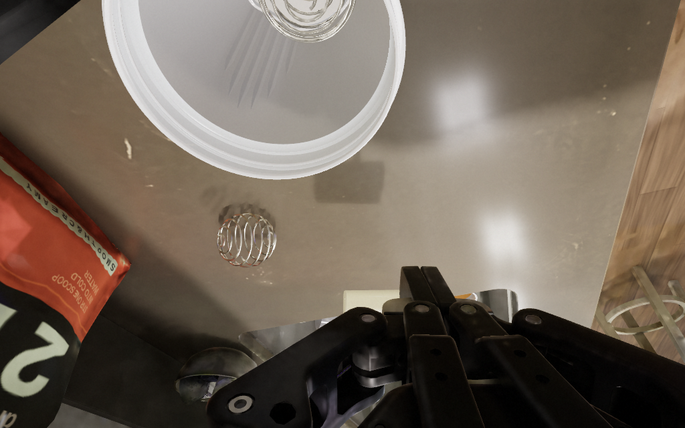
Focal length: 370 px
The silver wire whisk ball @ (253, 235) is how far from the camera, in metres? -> Estimated at 0.365 metres.
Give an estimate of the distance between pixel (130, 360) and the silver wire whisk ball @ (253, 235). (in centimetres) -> Approximately 32.2 centimetres.
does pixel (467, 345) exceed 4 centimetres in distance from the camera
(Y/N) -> Y.
